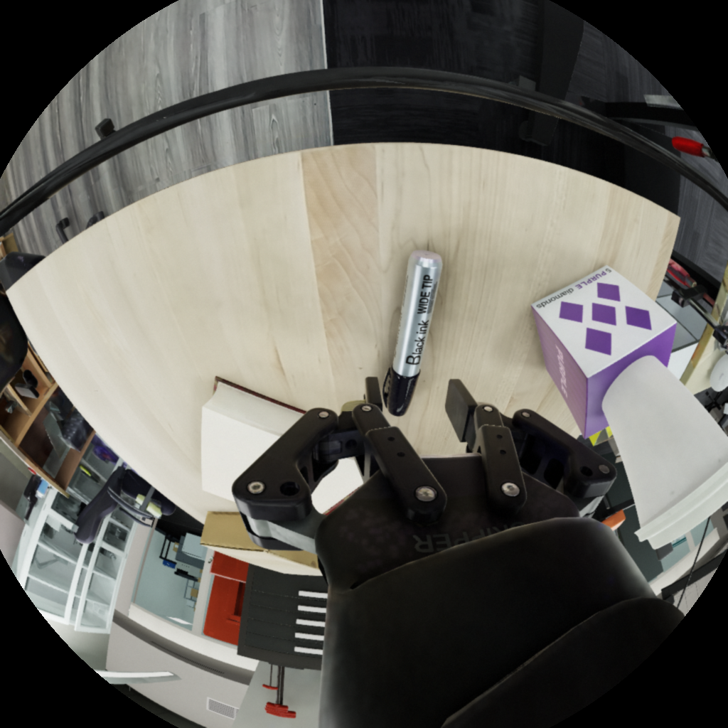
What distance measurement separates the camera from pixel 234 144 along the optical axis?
71.8 centimetres

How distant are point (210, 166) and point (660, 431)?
125.7 cm

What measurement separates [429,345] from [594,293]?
136 mm

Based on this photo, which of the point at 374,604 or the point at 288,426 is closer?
the point at 374,604

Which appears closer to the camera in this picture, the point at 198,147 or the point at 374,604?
the point at 374,604

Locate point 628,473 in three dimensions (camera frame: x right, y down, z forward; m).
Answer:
(0.153, 0.063, 0.103)

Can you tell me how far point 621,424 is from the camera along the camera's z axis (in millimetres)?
113

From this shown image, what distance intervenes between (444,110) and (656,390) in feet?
3.384

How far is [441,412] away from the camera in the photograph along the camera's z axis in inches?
10.51

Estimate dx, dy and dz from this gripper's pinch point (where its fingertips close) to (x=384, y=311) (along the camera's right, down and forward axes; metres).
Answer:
(-0.014, -0.054, 0.027)

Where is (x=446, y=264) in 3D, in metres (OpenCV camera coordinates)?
(0.054, -0.065, 0.171)

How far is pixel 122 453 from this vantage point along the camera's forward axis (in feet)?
1.286

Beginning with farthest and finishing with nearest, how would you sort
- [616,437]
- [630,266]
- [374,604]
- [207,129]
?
[207,129]
[630,266]
[616,437]
[374,604]

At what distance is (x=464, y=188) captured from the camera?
13.8 centimetres

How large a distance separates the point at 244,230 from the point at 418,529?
183mm

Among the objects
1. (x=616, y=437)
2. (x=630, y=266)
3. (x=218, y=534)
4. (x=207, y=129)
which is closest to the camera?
(x=616, y=437)

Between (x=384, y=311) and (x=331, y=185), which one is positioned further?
(x=384, y=311)

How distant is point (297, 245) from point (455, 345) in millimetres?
138

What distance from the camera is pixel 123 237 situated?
0.148 m

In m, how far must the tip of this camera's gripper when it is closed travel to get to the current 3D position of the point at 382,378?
0.070

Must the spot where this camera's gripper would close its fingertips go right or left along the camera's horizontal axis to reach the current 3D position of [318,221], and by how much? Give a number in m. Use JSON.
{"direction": "left", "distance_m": 0.057}

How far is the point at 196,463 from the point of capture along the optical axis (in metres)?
0.368

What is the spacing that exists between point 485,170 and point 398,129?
34.83 inches

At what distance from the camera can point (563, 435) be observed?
3.83 inches

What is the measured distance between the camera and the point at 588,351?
131 mm

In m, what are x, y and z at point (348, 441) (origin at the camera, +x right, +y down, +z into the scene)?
(-0.007, 0.033, 0.118)

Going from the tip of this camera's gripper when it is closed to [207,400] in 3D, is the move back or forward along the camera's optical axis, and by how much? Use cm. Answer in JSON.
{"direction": "forward", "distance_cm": 9.6}
